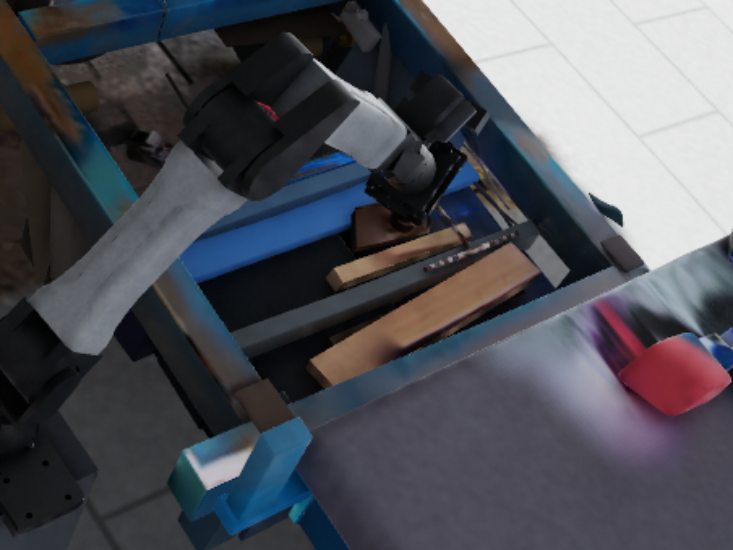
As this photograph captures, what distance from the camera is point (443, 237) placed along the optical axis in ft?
5.77

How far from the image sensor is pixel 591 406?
1349 mm

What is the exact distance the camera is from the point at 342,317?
162.2 cm

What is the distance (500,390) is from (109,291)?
1.370ft

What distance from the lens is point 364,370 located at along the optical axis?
156.3 centimetres

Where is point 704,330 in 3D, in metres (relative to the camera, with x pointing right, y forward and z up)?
(0.380, 1.476, -0.062)

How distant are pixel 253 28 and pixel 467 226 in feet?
1.42

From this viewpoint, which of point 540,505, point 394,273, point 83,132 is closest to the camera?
point 540,505

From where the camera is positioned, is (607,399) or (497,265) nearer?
(607,399)

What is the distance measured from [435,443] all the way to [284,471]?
16.3cm

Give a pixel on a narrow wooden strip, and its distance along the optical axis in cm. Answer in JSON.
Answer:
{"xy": [347, 279], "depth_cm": 163.4}

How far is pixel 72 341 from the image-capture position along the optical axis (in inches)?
44.25

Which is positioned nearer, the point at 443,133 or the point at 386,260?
the point at 443,133

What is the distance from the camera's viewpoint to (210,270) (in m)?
1.59

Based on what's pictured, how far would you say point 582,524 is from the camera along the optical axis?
1.25 m

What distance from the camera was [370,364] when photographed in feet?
5.16

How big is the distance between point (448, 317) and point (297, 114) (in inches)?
23.50

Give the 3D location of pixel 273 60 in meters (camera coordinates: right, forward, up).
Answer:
(-0.080, 1.127, 0.184)
